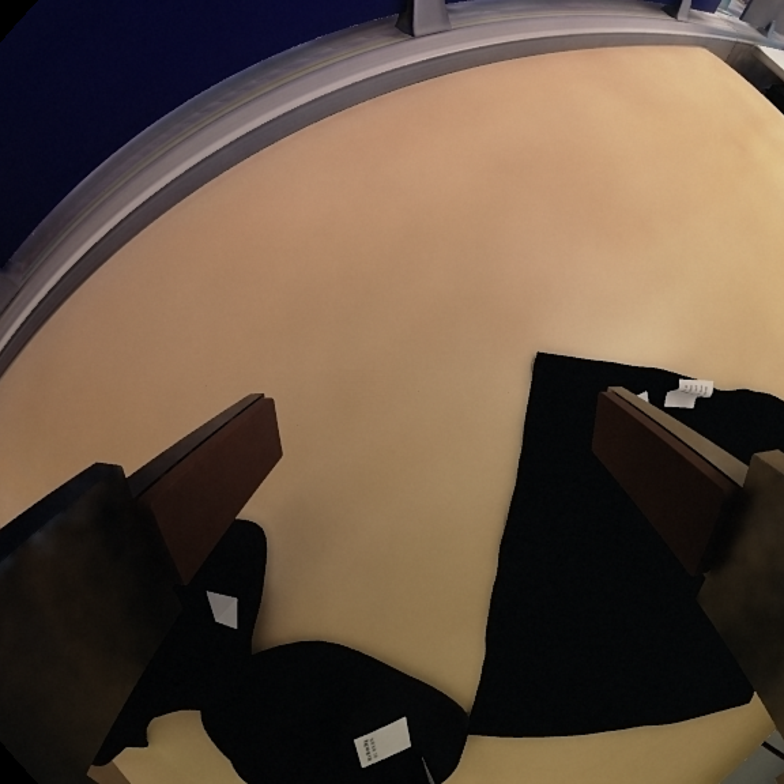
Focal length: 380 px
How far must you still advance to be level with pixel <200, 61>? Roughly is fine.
0.22 m forward.
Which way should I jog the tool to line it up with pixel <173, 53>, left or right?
Looks like left.
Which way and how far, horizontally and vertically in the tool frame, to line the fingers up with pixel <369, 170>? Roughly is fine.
It's 0.06 m left and 0.14 m up in the gripper's frame.
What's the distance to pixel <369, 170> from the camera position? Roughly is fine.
Close to 0.32 m.
